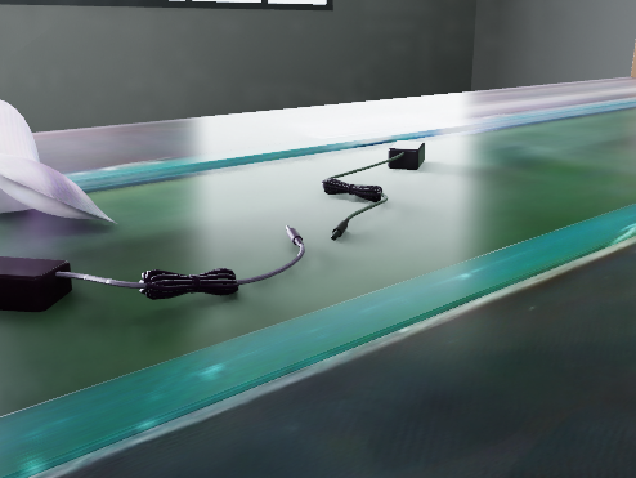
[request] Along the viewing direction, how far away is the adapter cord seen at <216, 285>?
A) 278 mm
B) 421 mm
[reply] B) 421 mm
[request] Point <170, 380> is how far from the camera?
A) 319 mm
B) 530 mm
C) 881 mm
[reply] A) 319 mm
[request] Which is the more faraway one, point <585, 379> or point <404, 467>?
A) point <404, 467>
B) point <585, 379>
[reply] B) point <585, 379>
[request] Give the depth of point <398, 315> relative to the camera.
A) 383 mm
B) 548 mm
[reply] A) 383 mm
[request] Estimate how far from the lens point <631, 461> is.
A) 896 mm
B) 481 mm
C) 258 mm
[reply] C) 258 mm
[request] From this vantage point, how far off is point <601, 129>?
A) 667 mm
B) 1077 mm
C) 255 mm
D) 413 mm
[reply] B) 1077 mm
